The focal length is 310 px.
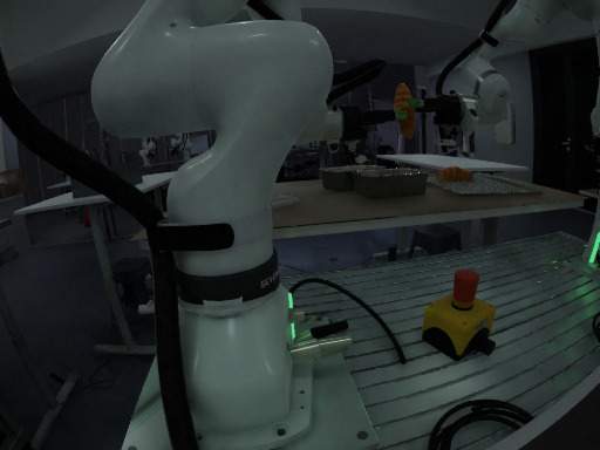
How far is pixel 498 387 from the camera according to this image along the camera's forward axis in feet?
0.899

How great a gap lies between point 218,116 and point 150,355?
5.384 feet

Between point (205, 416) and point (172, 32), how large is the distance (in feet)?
1.175

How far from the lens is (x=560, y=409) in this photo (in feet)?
0.594

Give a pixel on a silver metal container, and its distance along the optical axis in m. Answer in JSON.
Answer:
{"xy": [409, 181], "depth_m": 0.721}

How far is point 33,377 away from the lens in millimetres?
863

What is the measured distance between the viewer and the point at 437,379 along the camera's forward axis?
1.022 feet

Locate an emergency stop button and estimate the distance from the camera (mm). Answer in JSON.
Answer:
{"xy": [465, 321], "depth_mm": 326}

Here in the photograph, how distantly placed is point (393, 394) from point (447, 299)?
0.154 metres

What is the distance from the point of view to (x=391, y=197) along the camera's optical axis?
0.726m

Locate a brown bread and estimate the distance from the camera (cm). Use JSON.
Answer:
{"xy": [400, 103], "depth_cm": 72.5}

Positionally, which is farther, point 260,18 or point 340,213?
point 340,213

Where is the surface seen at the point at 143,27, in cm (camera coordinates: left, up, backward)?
(14.8, 18.6, -22.4)

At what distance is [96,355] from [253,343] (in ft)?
5.715

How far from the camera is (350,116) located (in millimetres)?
702

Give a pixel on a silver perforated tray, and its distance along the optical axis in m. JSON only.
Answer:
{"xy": [482, 186], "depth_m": 0.836}

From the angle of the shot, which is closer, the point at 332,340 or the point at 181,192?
the point at 181,192

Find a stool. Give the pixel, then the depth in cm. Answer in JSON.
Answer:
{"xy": [433, 234], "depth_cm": 176.9}

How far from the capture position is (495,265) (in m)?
0.587

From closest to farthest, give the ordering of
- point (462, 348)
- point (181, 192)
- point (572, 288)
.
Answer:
point (181, 192) < point (462, 348) < point (572, 288)

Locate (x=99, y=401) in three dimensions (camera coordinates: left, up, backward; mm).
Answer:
(953, -836, -1081)

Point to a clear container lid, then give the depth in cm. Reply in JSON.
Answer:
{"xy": [283, 200], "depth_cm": 69.0}

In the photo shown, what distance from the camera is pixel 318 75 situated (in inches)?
9.85
